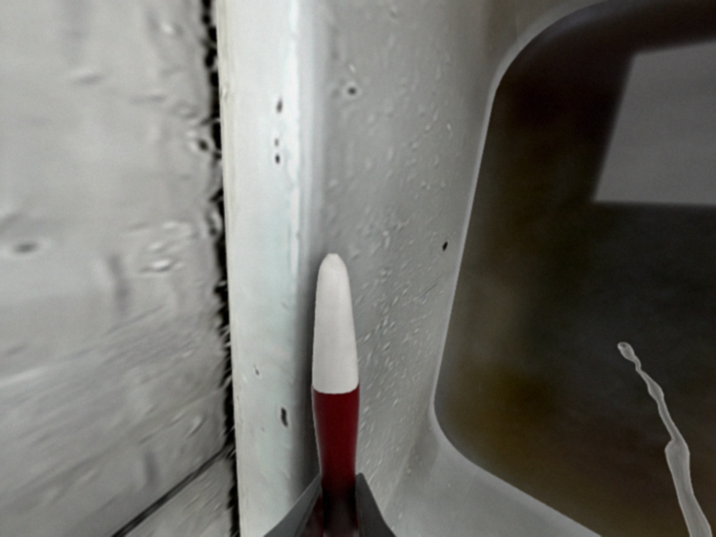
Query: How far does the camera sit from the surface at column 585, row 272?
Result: From the lens, the surface at column 585, row 272 is about 18.6 centimeters away.
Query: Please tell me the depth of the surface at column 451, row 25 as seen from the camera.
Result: Seen from the camera, the surface at column 451, row 25 lies at a depth of 11.7 centimeters.
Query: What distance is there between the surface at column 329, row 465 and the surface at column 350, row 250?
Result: As the crow flies, the surface at column 329, row 465 to the surface at column 350, row 250 is 6.8 centimeters.
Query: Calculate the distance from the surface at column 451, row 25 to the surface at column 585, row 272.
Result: Measured in 3D, the distance from the surface at column 451, row 25 to the surface at column 585, row 272 is 18.3 centimeters.
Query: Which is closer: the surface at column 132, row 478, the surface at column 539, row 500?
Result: Measured from the camera, the closer of the surface at column 132, row 478 and the surface at column 539, row 500 is the surface at column 132, row 478.
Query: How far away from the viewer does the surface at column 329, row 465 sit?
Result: Looking through the camera, the surface at column 329, row 465 is about 7.8 centimeters away.
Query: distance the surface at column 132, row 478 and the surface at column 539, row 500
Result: The segment joining the surface at column 132, row 478 and the surface at column 539, row 500 has a length of 31.5 centimeters.
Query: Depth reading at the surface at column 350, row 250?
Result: The camera is separated from the surface at column 350, row 250 by 8.9 centimeters.
